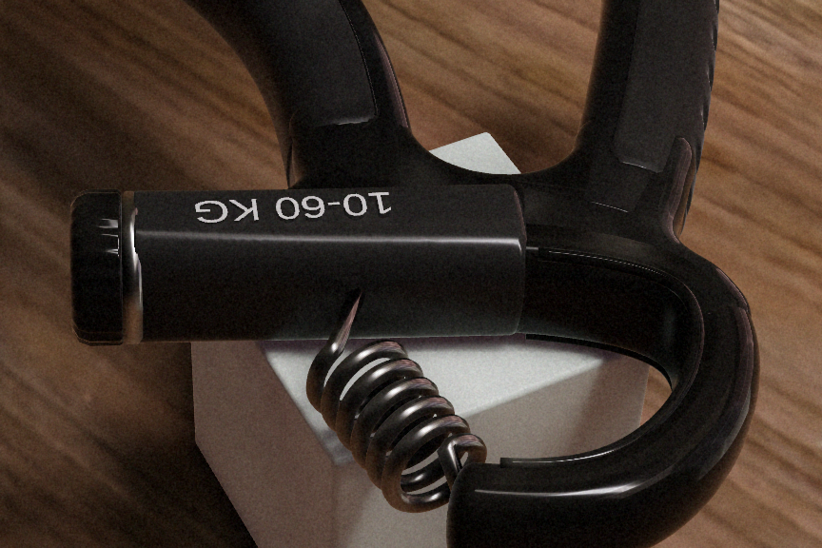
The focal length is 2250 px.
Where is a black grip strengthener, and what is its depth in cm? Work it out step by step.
Pixel: (338, 95)
Opposite edges: (69, 274), (726, 274)
Apparent size = 726 − 69 = 657 px
Physical size ≈ 9.3 cm
Depth = focal length × physical size / apparent size = 2250 × 9.3 / 657 = 31.8 cm
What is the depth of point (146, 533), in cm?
37.1
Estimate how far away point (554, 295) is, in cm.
32.6
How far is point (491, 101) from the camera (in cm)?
45.1
